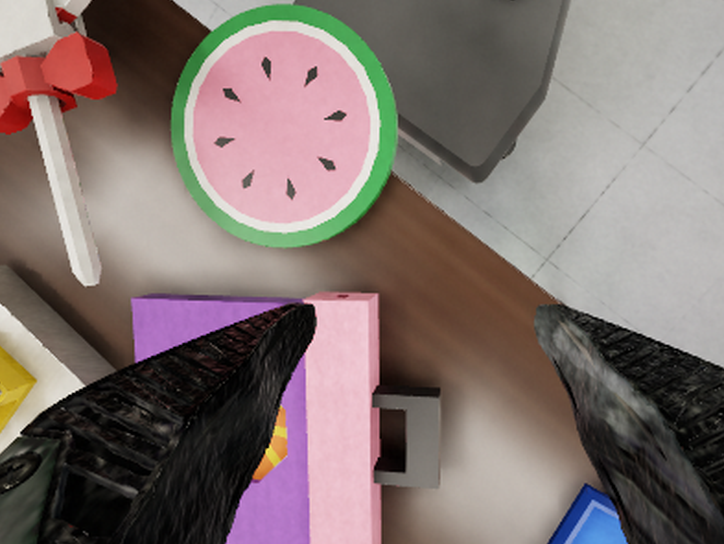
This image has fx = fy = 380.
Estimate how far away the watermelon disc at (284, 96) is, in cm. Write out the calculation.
True size ≈ 13.1 cm
Edges: (284, 3), (284, 246)
Apparent size = 246 − 3 = 243 px
Distance = focal length × true size ÷ apparent size = 380 × 13.1 ÷ 243 = 20.5 cm
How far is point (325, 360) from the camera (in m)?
0.20
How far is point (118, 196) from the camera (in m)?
0.23
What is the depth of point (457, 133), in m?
0.79
